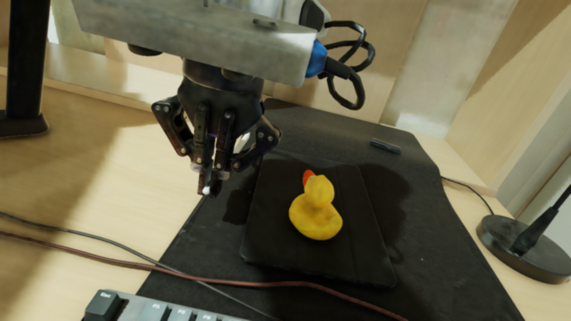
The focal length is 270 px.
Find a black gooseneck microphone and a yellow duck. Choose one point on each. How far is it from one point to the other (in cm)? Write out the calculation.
Black gooseneck microphone: pixel (546, 259), depth ≈ 38.1 cm
Yellow duck: pixel (315, 201), depth ≈ 31.7 cm
Difference in the image plane ≈ 34.3 cm
Depth difference = 38.1 - 31.7 = 6.4 cm
Total distance = sqrt(difference in the image plane^2 + depth difference^2) = sqrt(34.3^2 + 6.4^2) = 34.9 cm
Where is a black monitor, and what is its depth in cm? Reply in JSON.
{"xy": [32, 31], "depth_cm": 36.4}
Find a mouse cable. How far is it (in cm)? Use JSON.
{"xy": [82, 252], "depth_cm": 26.2}
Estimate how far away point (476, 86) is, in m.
0.67
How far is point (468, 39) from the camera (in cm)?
68.9
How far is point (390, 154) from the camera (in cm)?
57.6
